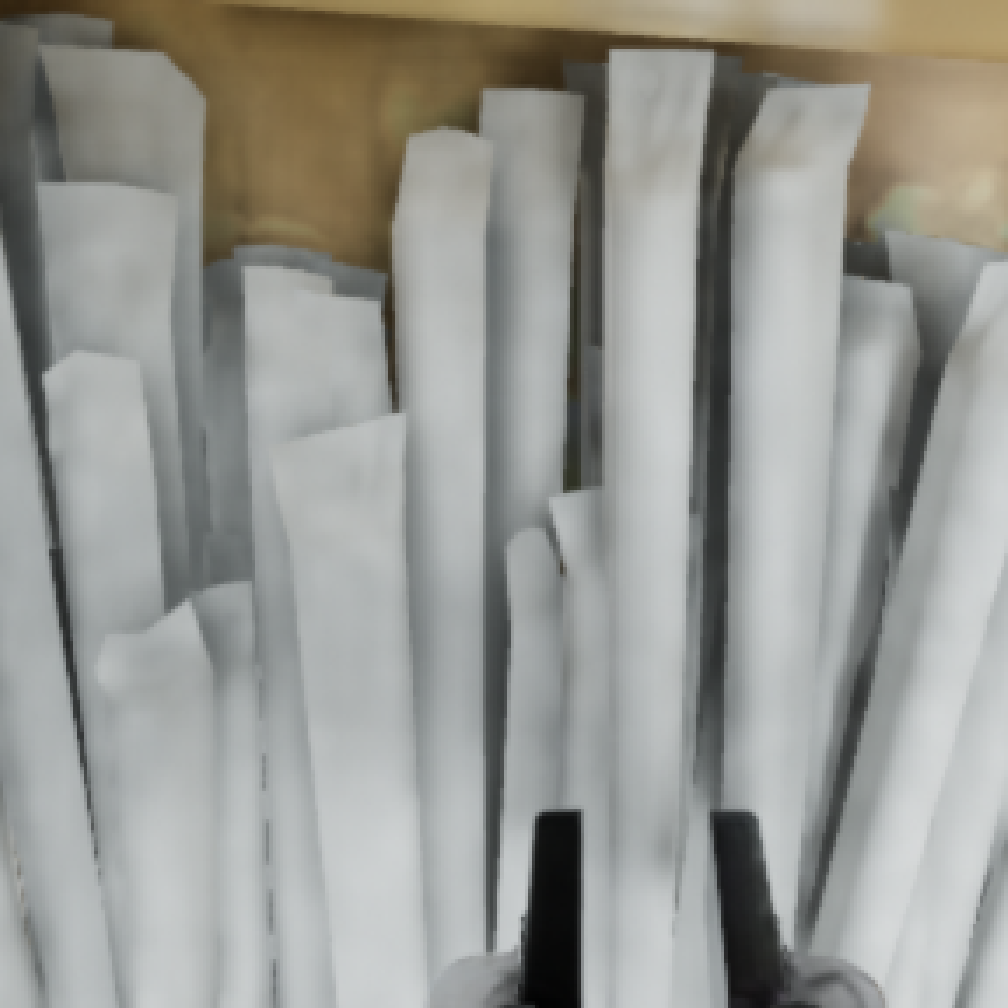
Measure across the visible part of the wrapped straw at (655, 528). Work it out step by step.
Physical span: about 1.3 cm
Opposite edges: (602, 526), (689, 530)
Span in pixels = sqrt((689 - 602)^2 + (530 - 526)^2) = 87 px
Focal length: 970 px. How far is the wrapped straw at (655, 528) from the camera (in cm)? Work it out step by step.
Distance = focal length * physical span / span in pixels = 970 * 1.3 / 87 = 14.5 cm
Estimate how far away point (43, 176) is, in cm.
14.6
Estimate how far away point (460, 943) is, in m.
0.189
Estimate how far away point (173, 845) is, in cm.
15.6
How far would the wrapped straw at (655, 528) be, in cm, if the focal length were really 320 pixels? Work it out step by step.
Distance = focal length * physical span / span in pixels = 320 * 1.3 / 87 = 4.8 cm
